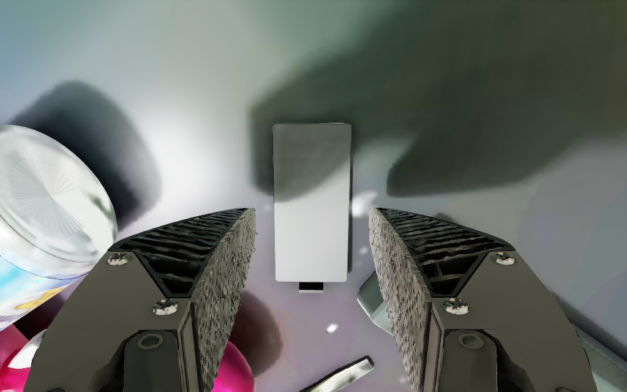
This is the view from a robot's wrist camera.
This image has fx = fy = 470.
Work out how far the grey rectangular slab at (307,258) is from the camera's viewpoint. Answer in mm.
Approximately 181 millimetres.
Range to pixel (569,376), in mm?
I'd estimate 70 millimetres.
closer one? pixel (354,65) / pixel (130,267)
Pixel (130,267) is closer.
How long would a straight line from the grey rectangular slab at (307,258) to pixel (130,267) be, in mm?
Somewhere around 88 millimetres.
I'm wondering how far pixel (354,65) is from pixel (432,78). Answer in mm.
Somewhere around 27 millimetres.
How far from the camera would you say pixel (416,305) is, in mm?
Roughly 98 millimetres from the viewpoint.
Camera distance of pixel (54,176), in mm?
That's 157 millimetres.
Pixel (132,324) — depth, in mm?
Estimated at 83 millimetres.
